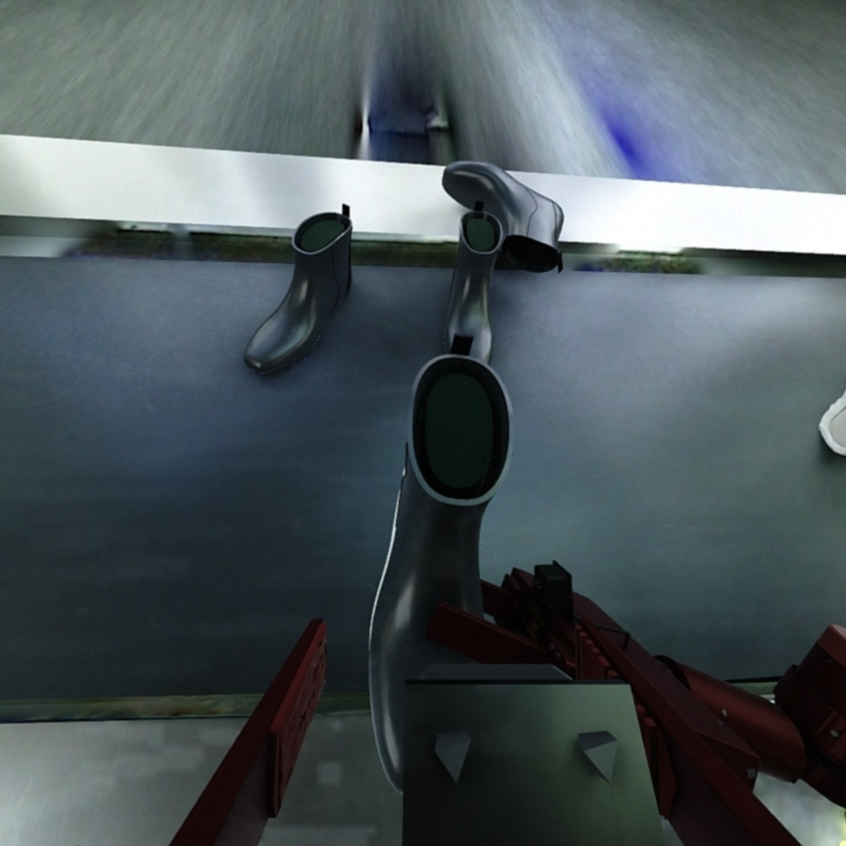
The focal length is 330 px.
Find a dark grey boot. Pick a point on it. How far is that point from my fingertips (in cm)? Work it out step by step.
Where the fingertips would meet: pixel (450, 649), depth ≈ 12.4 cm
Dark grey boot: pixel (318, 280), depth ≈ 50.4 cm
Forward = object depth − fingertip depth = 50.4 − 12.4 = 38.0 cm
Right of the fingertips ≈ -16.6 cm
Down from the fingertips ≈ -27.4 cm
Distance = √(forward² + right² + down²) = √(38.0² + (-16.6)² + (-27.4)²) = 49.7 cm
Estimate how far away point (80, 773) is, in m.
0.295
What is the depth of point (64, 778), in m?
0.294
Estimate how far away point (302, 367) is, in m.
0.532
